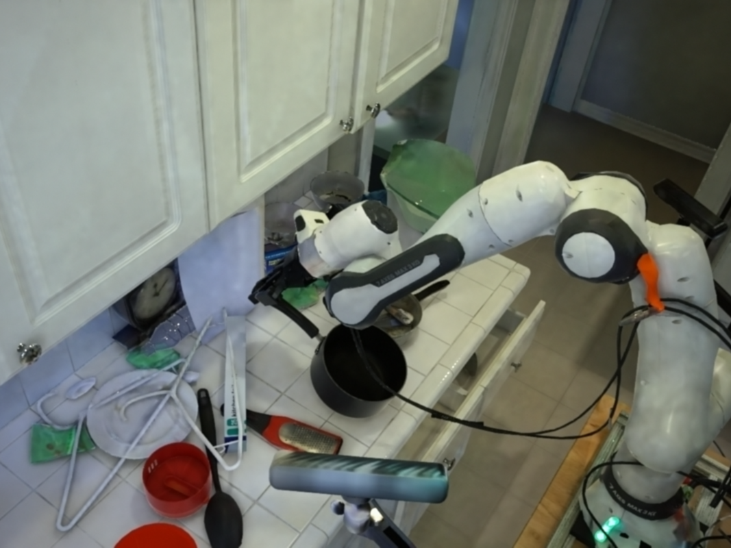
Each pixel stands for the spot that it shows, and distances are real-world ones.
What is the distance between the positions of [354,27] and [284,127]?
0.696 ft

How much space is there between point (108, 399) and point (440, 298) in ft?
2.568

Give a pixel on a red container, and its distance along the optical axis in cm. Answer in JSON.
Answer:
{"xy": [177, 469], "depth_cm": 134.9}

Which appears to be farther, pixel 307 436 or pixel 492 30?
pixel 492 30

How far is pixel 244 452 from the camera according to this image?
1.420 metres

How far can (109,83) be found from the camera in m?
0.835

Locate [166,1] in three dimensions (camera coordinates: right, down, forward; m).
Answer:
(-0.231, -0.317, 0.853)

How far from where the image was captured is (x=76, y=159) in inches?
33.23

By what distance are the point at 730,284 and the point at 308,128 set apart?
177.5 centimetres

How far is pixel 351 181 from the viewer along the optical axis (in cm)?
200.0

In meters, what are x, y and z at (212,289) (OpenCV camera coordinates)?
(-0.329, 0.033, 1.584)

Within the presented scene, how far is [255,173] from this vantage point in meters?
1.180

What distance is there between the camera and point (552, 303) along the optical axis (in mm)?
3108

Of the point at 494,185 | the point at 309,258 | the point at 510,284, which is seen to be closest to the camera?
the point at 494,185

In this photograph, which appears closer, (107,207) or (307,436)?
(107,207)

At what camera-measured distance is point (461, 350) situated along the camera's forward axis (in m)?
1.657

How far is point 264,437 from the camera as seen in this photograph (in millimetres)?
1446

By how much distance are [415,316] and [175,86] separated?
0.895 m
